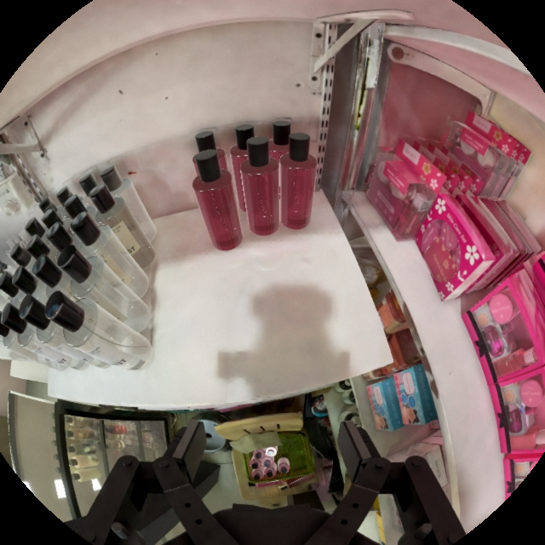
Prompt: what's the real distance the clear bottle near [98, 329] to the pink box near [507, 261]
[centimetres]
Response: Approximately 56.0 centimetres.

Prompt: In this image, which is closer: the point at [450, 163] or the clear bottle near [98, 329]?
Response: The clear bottle near [98, 329].

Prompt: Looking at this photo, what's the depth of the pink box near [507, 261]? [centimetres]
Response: Approximately 22.3 centimetres.

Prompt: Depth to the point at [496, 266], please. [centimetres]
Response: Approximately 23.1 centimetres.

